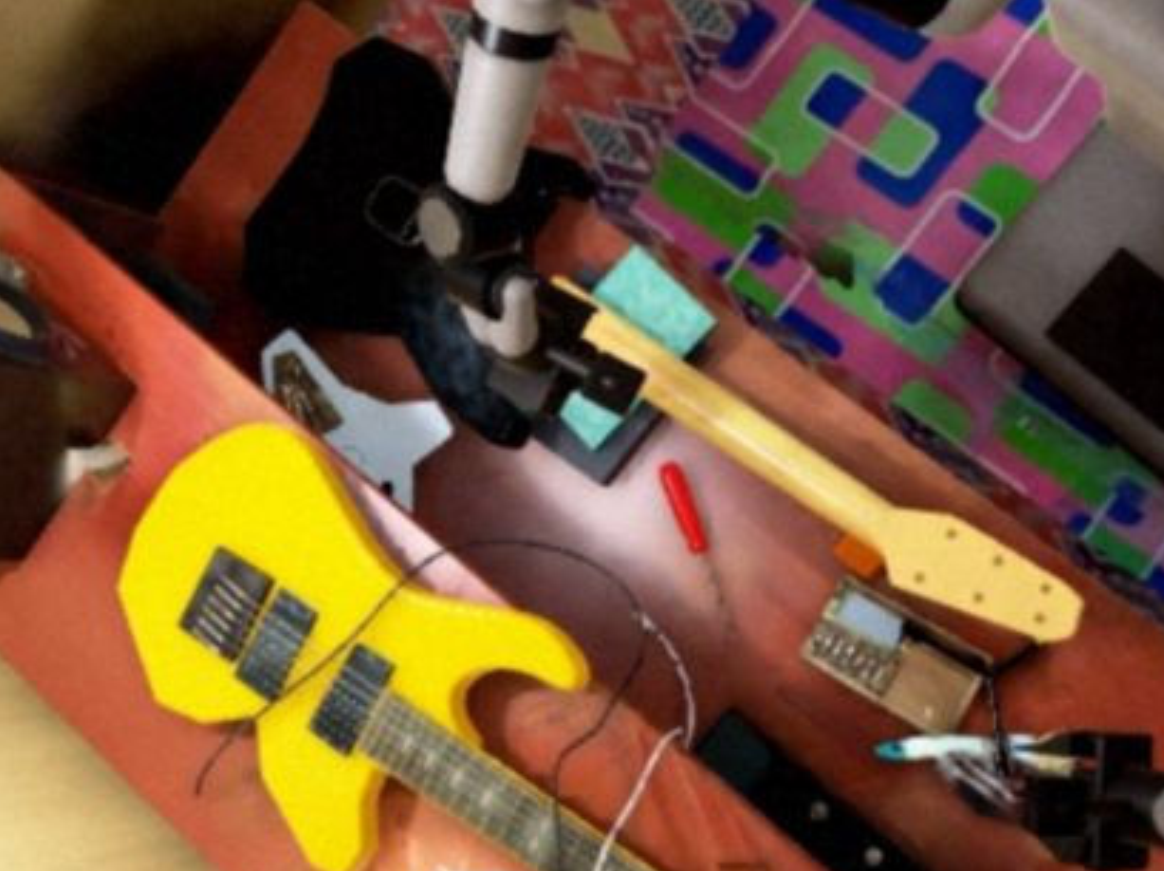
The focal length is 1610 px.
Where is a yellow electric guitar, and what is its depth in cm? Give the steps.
Position in the image: (209, 636)
Endpoints: (139, 649), (345, 489)
Apparent span = √((345 − 139)² + (649 − 489)²) = 261 px
Physical span ≈ 23.4 cm
Depth = focal length × physical span ÷ apparent span = 1610 × 23.4 ÷ 261 = 144.3 cm
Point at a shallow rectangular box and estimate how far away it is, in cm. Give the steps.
Position in the image: (932, 704)
Endpoints: (871, 702), (920, 614)
Apparent span = √((920 − 871)² + (702 − 614)²) = 101 px
Physical span ≈ 9.3 cm
Depth = focal length × physical span ÷ apparent span = 1610 × 9.3 ÷ 101 = 148.2 cm
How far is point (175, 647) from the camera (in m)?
1.395
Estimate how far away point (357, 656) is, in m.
1.324
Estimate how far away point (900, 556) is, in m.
1.395
